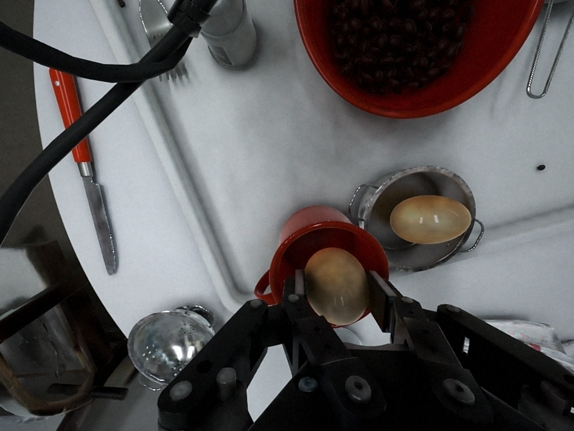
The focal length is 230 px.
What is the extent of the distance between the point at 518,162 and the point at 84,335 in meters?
1.030

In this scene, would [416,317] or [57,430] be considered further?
[57,430]

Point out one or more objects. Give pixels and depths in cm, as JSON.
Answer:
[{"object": "dark beans", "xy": [387, 13], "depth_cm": 17.8}, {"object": "knife", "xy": [99, 218], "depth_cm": 24.6}, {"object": "steel colander", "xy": [159, 331], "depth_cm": 27.3}, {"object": "egg", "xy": [336, 279], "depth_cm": 14.0}]

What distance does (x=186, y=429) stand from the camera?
0.201ft

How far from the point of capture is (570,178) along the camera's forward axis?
0.763 feet

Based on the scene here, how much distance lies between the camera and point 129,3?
7.73 inches

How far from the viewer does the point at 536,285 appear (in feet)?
0.887

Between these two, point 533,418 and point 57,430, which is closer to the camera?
point 533,418

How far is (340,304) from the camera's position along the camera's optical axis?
0.439 ft

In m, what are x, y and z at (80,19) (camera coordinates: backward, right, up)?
(-0.204, -0.184, 0.174)

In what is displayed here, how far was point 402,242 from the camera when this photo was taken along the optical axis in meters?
0.250

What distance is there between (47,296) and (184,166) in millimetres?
680

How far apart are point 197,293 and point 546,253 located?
1.330ft

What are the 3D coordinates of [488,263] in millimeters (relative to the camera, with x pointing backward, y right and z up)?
(-263, 232, -55)

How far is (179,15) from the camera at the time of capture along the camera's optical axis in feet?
0.261

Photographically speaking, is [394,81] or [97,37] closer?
[394,81]

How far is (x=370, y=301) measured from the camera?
0.144m

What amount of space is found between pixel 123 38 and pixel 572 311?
55.3cm
